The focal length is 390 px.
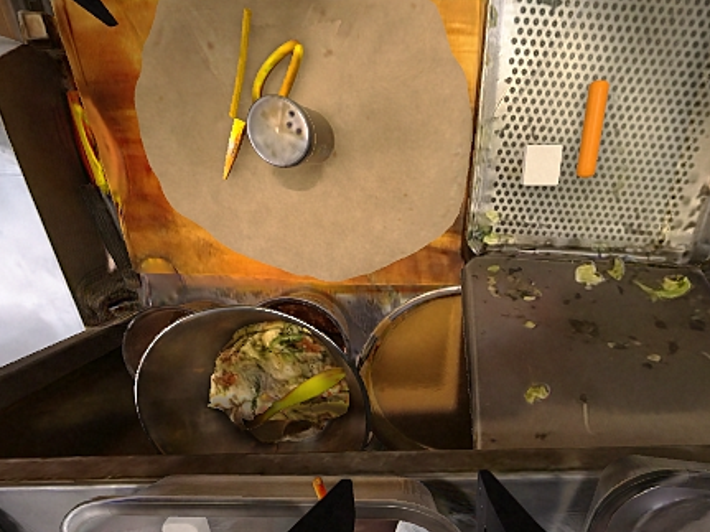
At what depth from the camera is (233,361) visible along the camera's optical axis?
54.2 cm

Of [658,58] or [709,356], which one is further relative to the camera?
[658,58]

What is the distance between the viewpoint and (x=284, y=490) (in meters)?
0.20

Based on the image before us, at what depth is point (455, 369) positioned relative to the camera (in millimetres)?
514

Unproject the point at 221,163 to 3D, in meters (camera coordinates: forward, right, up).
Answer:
(0.589, -0.158, 0.116)

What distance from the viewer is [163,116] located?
590 millimetres

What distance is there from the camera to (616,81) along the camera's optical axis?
1.457 ft

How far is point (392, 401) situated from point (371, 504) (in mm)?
400

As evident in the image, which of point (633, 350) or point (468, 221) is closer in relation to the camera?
point (633, 350)

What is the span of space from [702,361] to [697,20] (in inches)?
14.14

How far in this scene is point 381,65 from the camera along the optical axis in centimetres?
52.7

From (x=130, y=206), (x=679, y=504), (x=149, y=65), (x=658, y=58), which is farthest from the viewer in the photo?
(x=130, y=206)

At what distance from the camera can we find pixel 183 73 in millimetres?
574

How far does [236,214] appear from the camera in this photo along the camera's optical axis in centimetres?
60.0

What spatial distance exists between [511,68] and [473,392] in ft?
1.18

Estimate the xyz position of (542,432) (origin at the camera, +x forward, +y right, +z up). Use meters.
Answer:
(0.296, 0.164, -0.146)

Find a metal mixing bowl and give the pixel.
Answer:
(165, 381)

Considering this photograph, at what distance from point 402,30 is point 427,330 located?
35.1 centimetres
